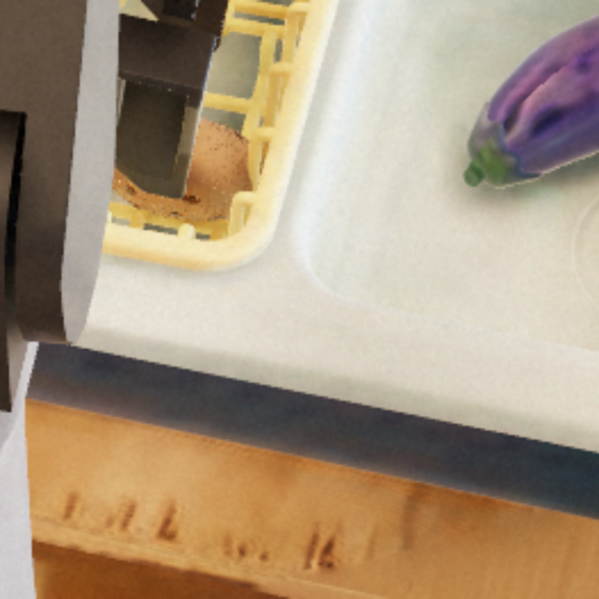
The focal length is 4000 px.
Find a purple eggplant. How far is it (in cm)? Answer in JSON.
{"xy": [575, 119], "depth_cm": 121.5}
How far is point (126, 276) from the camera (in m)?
1.149
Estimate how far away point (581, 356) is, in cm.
112.3
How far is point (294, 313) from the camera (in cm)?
113.8
